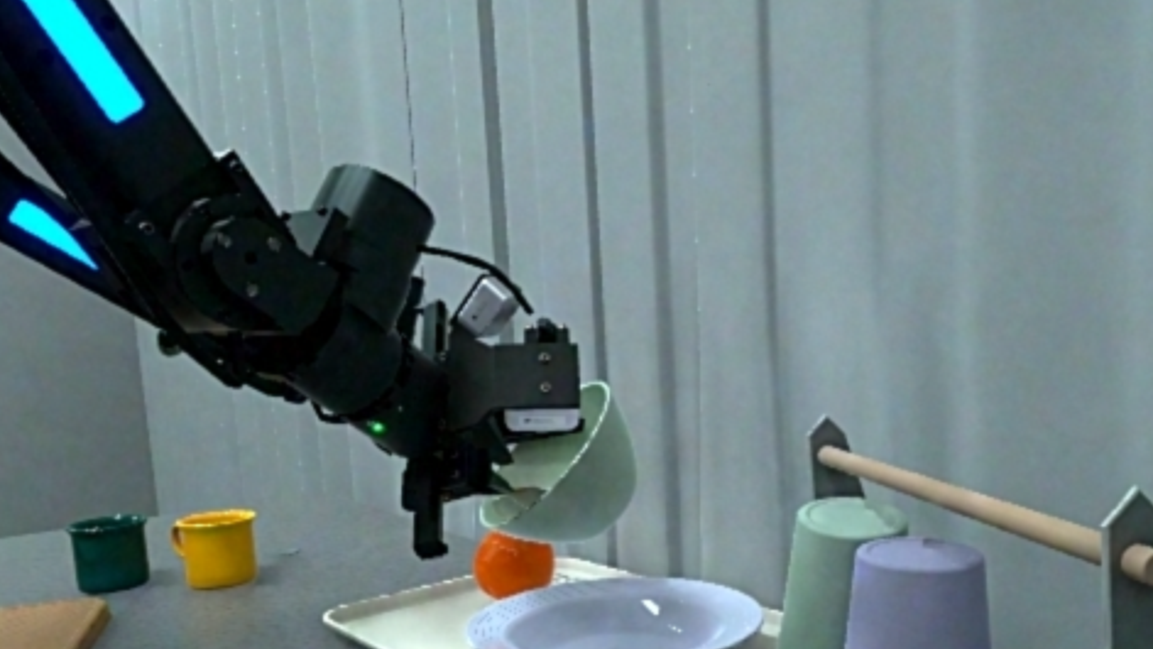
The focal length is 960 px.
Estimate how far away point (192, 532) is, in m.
1.003
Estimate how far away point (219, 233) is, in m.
0.411
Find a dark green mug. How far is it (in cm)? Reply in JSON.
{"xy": [121, 542], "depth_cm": 101.9}
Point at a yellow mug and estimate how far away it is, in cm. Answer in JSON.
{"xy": [211, 562], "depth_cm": 100.7}
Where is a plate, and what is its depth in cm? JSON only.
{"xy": [603, 645], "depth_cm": 76.0}
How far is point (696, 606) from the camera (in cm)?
78.2
